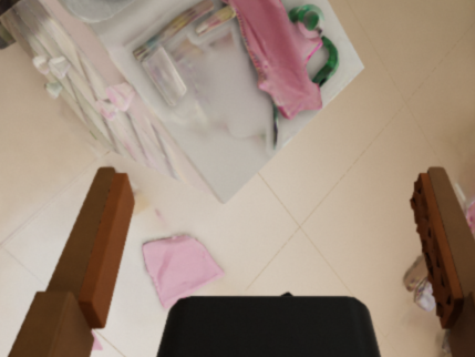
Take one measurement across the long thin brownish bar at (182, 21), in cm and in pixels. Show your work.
Actual span ~ 13.1 cm
Edges: (134, 57), (211, 0)
Apparent span = sqrt((211 - 134)**2 + (57 - 0)**2) = 96 px
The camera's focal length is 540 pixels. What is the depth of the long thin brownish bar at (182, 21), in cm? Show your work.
Depth = focal length * actual span / apparent span = 540 * 13.1 / 96 = 73.7 cm
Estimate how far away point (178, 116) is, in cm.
72.3
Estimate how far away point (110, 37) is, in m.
0.668
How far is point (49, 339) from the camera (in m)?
0.098
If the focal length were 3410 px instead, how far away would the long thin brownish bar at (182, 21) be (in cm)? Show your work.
Depth = focal length * actual span / apparent span = 3410 * 13.1 / 96 = 465.3 cm
